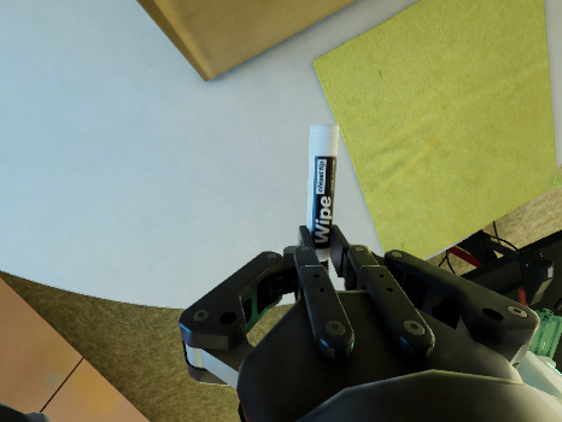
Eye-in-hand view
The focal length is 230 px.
Range to the surface at (145, 334)? [mm] Just the number.
Answer: 1225
Range to the surface at (185, 330)? [mm] Just the number.
Answer: 79
Range to the yellow cloth at (425, 145)? [mm] Just the number.
Answer: 339
